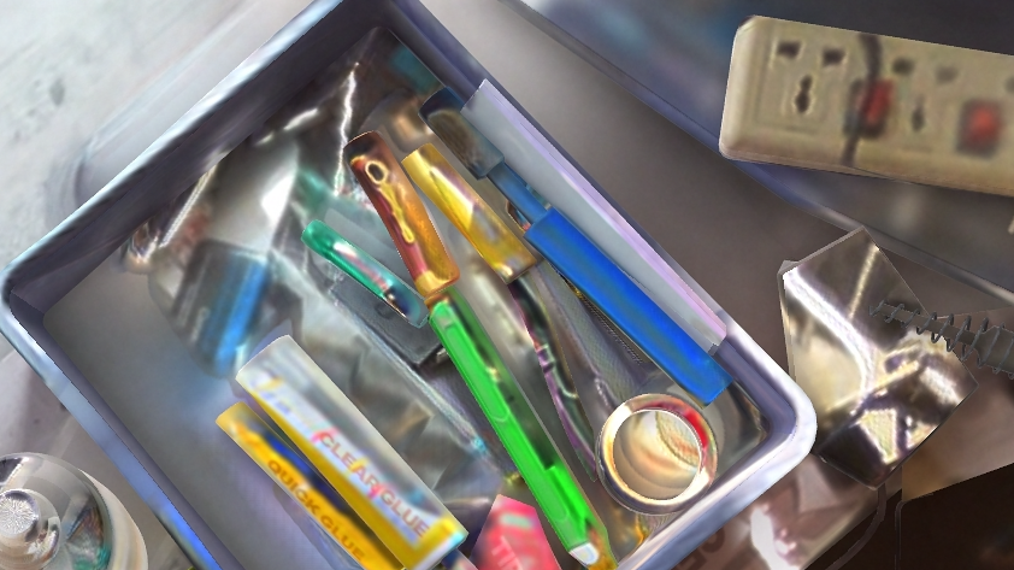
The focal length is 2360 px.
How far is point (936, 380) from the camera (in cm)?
105.4
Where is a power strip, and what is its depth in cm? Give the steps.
Pixel: (807, 106)
Opposite edges: (916, 184), (936, 43)
Apparent size = sqrt((936 - 916)^2 + (184 - 43)^2) = 142 px
True size: about 6.3 cm
Depth = focal length * true size / apparent size = 2360 * 6.3 / 142 = 104.7 cm
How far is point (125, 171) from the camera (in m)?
1.05
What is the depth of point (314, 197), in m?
1.10
